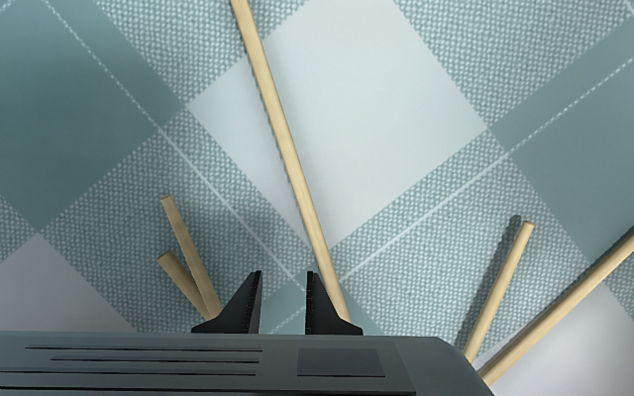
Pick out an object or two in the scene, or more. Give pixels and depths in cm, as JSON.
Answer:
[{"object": "wooden chopstick", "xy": [513, 352], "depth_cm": 23.5}]

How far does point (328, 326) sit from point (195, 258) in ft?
0.289

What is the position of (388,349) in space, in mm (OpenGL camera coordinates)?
(6, -12, -48)

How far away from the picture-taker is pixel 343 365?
4.3 centimetres

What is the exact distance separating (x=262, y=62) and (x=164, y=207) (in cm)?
6.1

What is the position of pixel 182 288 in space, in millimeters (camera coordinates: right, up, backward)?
(-50, -33, -226)

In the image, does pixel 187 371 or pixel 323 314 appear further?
pixel 323 314

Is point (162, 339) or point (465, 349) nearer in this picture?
point (162, 339)

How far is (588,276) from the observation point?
228 millimetres

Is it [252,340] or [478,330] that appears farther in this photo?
[478,330]

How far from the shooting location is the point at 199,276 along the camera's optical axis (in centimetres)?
22.0

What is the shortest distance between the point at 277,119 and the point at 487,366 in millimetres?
127

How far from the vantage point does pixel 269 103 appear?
0.208 metres

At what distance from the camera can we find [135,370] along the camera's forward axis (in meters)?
0.042

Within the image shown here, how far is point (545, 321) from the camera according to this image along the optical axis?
9.12 inches

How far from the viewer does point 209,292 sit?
0.222 m

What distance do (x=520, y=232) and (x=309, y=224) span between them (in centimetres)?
7.6

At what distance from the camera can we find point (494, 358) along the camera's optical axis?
240 millimetres
